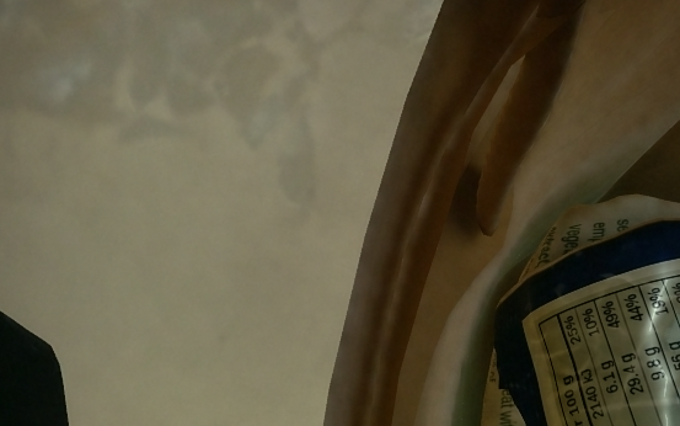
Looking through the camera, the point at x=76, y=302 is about 0.335 m away.
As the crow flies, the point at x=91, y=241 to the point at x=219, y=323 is 0.052 m.
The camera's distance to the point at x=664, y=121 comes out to 0.202 m.
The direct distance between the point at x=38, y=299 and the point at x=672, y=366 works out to 0.227 m.
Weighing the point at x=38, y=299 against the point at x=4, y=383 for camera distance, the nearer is the point at x=4, y=383.
